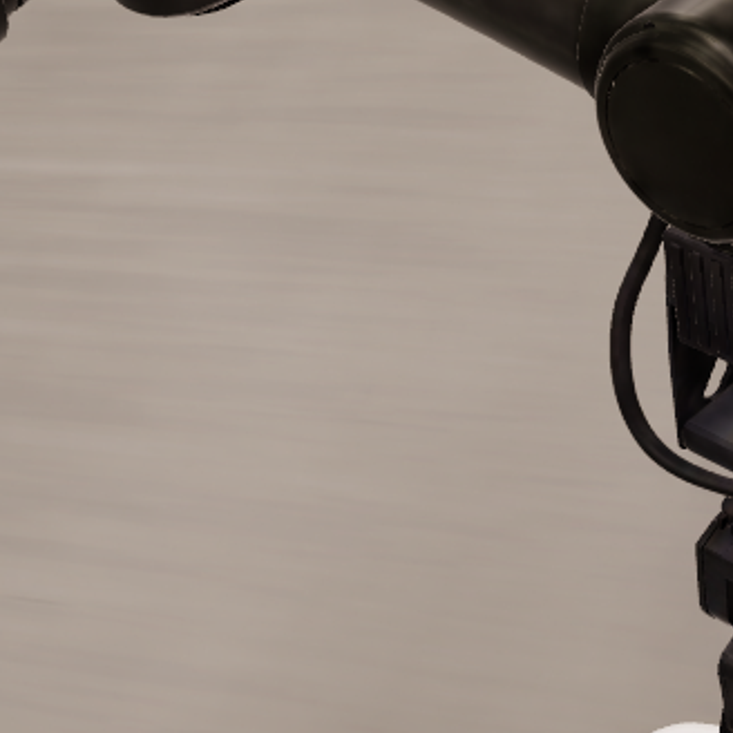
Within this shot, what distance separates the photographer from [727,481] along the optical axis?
0.601 m

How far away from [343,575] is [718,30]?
185.2cm

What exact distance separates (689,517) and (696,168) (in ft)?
5.877

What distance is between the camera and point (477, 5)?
567mm

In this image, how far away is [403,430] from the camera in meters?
2.497

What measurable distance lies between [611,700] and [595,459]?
0.421 metres

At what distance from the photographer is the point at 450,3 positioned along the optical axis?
580 millimetres

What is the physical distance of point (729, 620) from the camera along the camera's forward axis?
64.2cm

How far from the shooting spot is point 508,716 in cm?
205.5

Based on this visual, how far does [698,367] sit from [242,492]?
1.862m

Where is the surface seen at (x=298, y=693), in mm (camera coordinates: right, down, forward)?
(-82, 395, 2148)

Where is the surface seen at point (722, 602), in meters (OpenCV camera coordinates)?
(0.129, 0.086, 0.638)

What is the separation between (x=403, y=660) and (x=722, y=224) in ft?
5.563

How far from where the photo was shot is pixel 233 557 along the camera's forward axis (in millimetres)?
2360

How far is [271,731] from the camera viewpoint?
2.110 metres

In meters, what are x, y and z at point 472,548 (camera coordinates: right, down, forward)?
(0.137, 0.235, 2.284)

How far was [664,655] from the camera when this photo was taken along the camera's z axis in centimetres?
207.8
